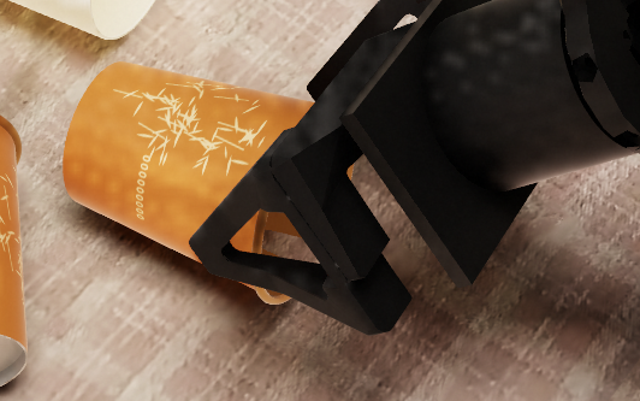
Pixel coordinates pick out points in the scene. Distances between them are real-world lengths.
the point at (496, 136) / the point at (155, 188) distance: 147 millimetres.
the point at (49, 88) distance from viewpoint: 735 millimetres.
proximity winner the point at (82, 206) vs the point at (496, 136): The point at (496, 136).
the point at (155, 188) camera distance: 646 millimetres.
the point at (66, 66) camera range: 741 millimetres.
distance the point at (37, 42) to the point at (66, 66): 17 millimetres.
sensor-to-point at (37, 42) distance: 748 millimetres.
